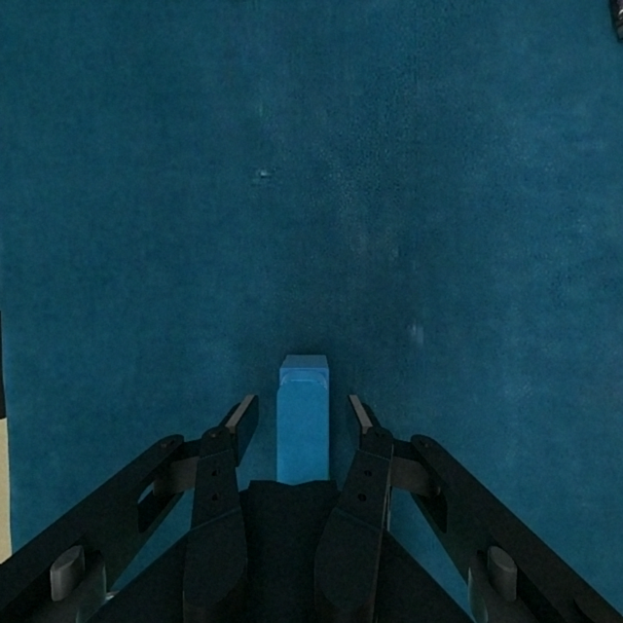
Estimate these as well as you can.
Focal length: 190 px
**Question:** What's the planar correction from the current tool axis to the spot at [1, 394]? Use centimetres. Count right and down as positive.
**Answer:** (-33.6, 2.6)

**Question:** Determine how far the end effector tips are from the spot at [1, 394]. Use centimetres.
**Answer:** 34.6

